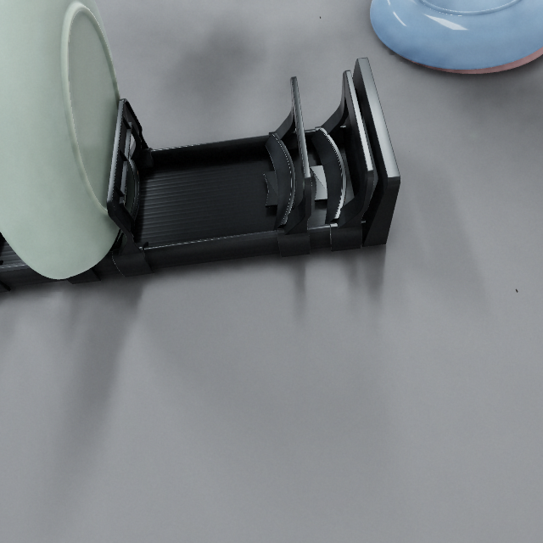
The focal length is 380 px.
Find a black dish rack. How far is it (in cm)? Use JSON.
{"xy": [194, 193], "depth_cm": 32.7}
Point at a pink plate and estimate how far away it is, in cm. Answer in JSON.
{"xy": [505, 66], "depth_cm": 36.9}
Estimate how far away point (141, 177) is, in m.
0.339
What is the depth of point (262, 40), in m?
0.421
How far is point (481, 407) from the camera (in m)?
0.242
